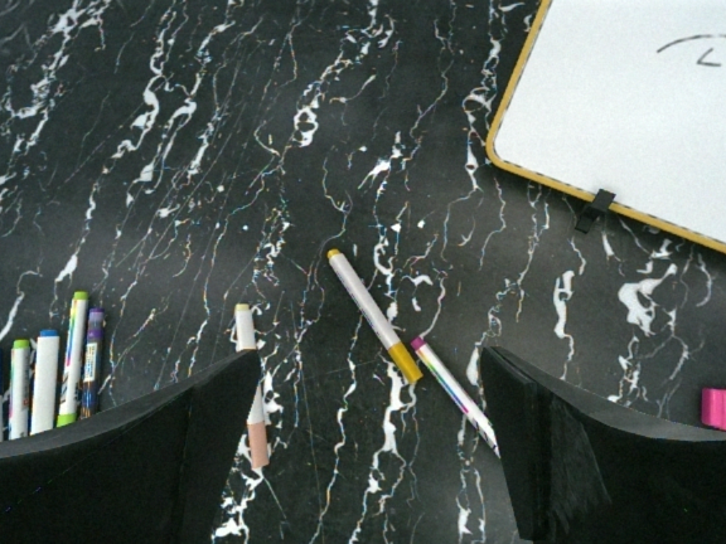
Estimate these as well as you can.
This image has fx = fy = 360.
**How far from the camera would you say the spot at (671, 392) is?**
about 9.0 inches

**How far from the camera would you say the purple pen at pixel (93, 362) is?**
about 12.8 inches

**How far from the camera would you say the spot at (367, 205) is?**
about 12.4 inches

**How far from the camera would you say the white pen at pixel (242, 320) is?**
about 11.9 inches

**How far from the camera would you say the spot at (393, 326) is?**
about 11.2 inches

**How far from the camera would you say the spot at (67, 418) is?**
about 12.5 inches

**Seen from the camera, which is farther off, the spot at (551, 484) or the spot at (490, 369)?**
the spot at (490, 369)

**What distance is there between the white pen at pixel (242, 320) and the purple pen at pixel (93, 362)?**
about 5.1 inches

